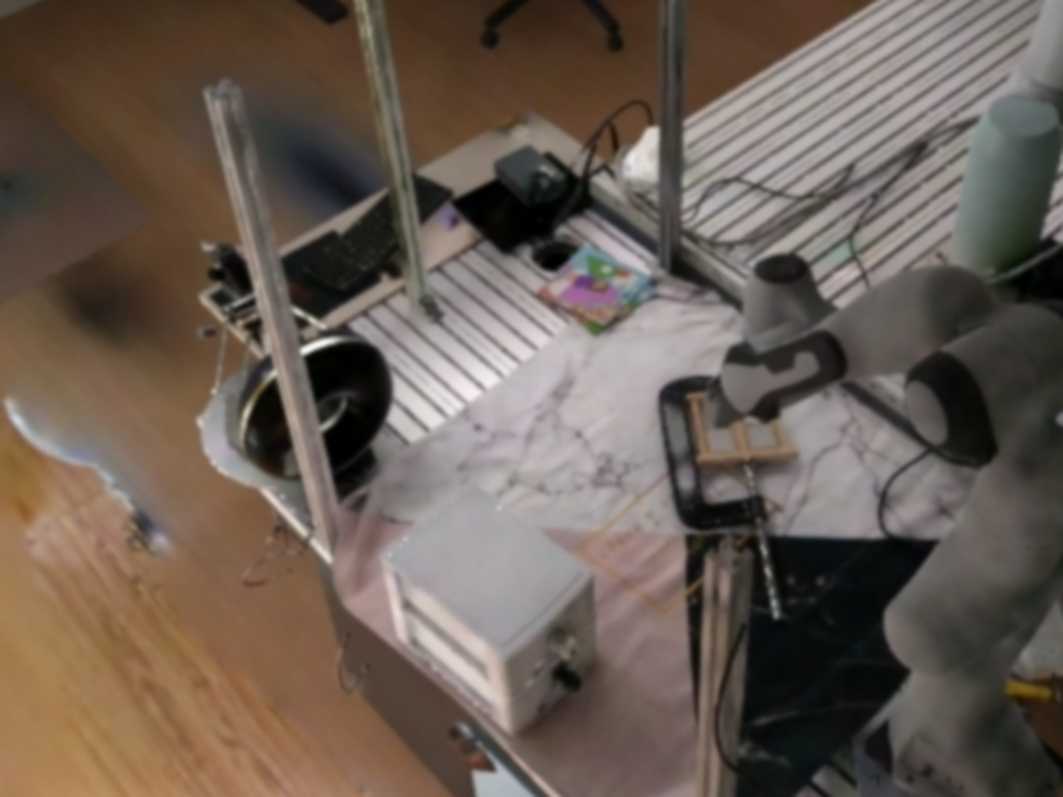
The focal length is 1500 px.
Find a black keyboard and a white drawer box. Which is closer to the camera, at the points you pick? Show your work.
Black keyboard: pixel (327, 266), depth ~ 263.0 cm
White drawer box: pixel (523, 653), depth ~ 189.8 cm
Compare the depths: 189.8 < 263.0
Closer to the camera: white drawer box
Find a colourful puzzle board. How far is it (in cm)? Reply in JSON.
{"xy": [595, 277], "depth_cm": 260.6}
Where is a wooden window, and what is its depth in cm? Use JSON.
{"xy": [764, 443], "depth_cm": 234.7}
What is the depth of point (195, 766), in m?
2.793
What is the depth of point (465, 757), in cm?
206.4
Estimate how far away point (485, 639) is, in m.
1.888
